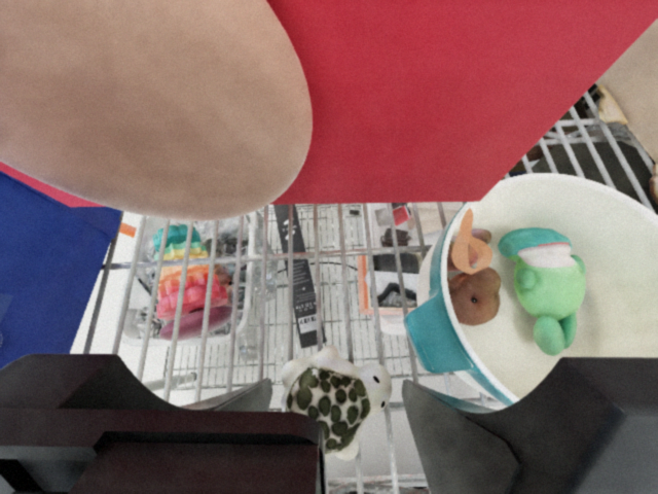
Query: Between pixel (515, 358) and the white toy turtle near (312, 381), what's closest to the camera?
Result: The white toy turtle near (312, 381).
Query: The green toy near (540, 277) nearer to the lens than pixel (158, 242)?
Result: Yes.
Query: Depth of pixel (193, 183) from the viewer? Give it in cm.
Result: 2.4 cm.
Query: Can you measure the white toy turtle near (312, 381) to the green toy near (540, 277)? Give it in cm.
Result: 14.6 cm.
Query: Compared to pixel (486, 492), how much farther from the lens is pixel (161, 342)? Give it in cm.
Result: 53.6 cm.
